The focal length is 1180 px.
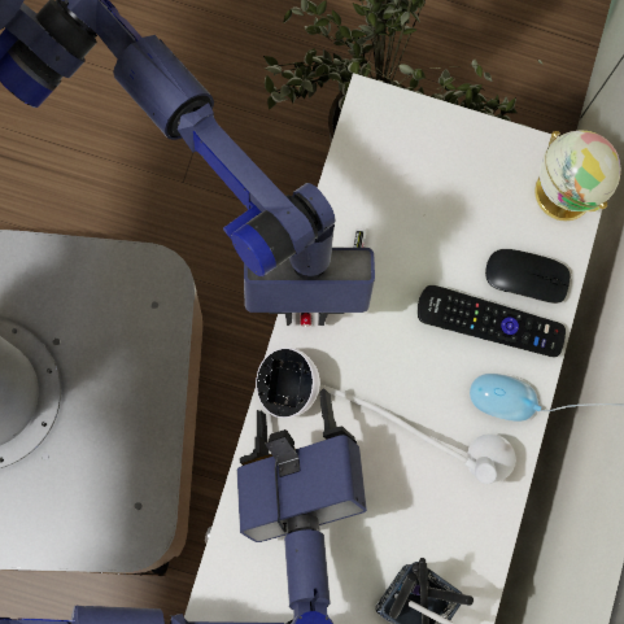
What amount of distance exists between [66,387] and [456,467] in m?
0.731

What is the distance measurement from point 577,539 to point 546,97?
1275mm

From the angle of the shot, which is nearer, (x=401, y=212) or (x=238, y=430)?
(x=401, y=212)

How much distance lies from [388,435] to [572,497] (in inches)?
9.69

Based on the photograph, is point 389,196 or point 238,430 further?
point 238,430

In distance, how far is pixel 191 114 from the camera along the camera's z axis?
1.241 m

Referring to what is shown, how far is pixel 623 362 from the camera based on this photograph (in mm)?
1419

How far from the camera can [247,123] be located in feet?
7.813

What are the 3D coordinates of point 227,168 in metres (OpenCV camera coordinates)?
(-0.086, -0.147, 1.227)

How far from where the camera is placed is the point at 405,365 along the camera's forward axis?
1514mm

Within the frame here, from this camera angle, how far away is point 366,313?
60.17 inches

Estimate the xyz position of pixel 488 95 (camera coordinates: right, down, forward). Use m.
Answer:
(0.360, -0.441, 2.417)

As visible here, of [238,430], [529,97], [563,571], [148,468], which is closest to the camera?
[563,571]

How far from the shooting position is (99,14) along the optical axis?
1.296 metres

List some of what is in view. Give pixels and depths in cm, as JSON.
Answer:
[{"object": "light blue mouse", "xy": [498, 398], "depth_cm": 147.5}, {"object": "potted plant", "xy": [341, 70], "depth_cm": 185.3}, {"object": "small globe", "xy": [561, 190], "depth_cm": 146.4}, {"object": "black remote control", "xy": [448, 312], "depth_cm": 150.7}, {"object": "black flat mouse", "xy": [542, 283], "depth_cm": 152.3}]

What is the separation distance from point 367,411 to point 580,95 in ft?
3.907

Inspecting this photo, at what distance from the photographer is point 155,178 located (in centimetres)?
234.8

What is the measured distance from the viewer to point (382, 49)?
192.3 cm
